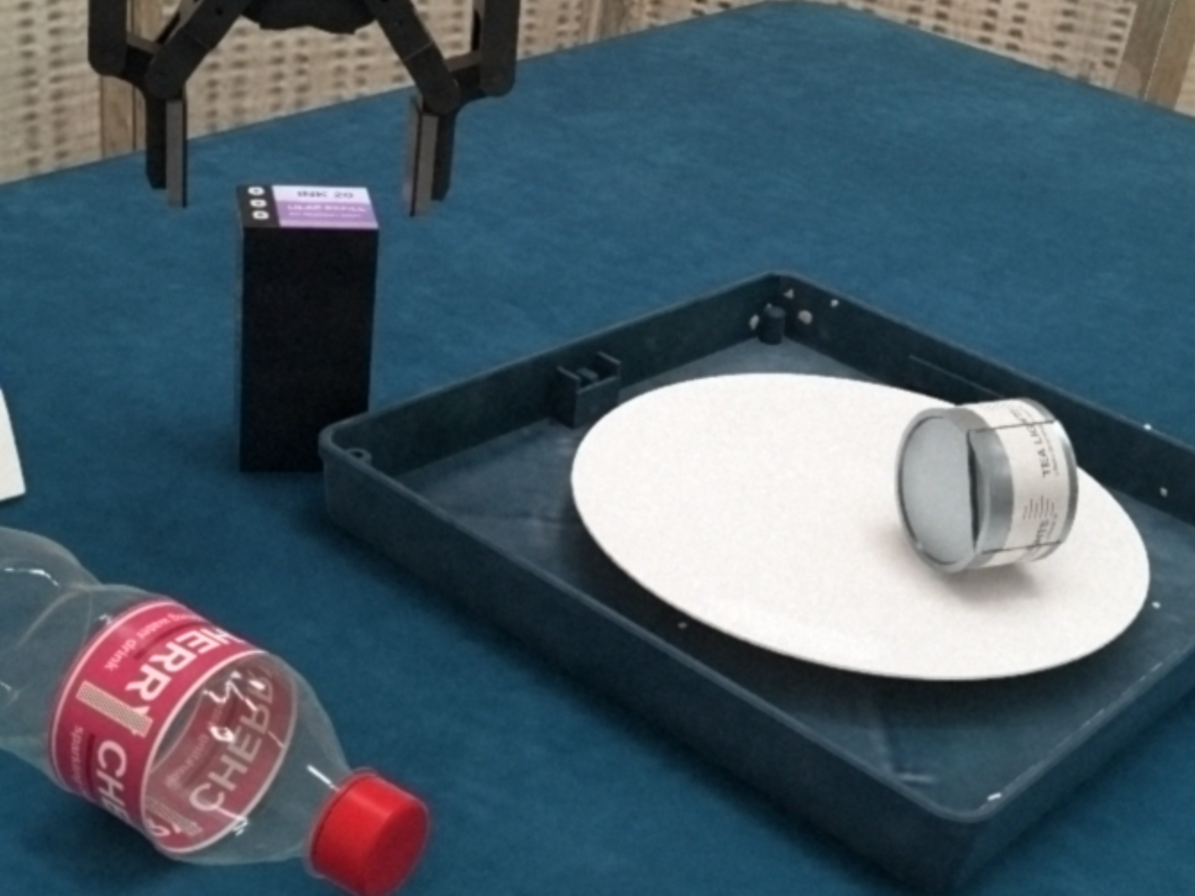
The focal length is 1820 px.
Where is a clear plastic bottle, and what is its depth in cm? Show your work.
Location: (183, 693)
Edges: (64, 788), (169, 598)
Size in pixels = √((169 - 64)² + (788 - 598)²) = 217 px
True size ≈ 5.9 cm
Distance = focal length · true size / size in pixels = 1820 · 5.9 / 217 = 49.5 cm
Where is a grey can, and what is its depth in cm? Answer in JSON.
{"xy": [938, 514], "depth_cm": 64.6}
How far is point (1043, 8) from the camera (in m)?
1.389
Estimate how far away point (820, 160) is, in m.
1.046
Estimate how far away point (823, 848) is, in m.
0.537
